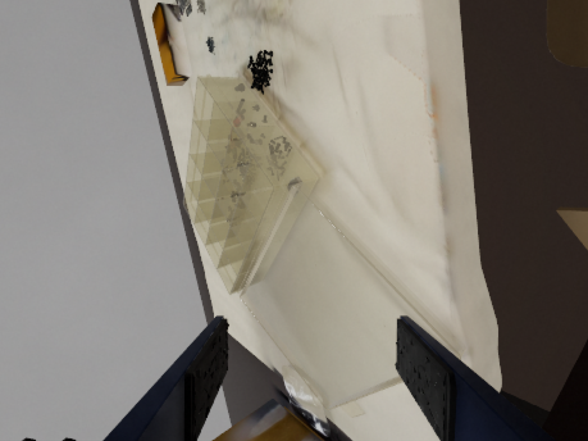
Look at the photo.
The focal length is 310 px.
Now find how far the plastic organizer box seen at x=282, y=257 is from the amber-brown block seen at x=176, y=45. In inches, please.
15.2
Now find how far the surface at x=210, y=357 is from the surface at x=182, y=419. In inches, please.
1.0
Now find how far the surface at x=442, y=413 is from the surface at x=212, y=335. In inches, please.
3.4
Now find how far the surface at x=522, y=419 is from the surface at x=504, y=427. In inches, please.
0.2
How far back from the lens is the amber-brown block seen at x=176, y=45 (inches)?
19.2
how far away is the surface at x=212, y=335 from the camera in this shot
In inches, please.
5.0
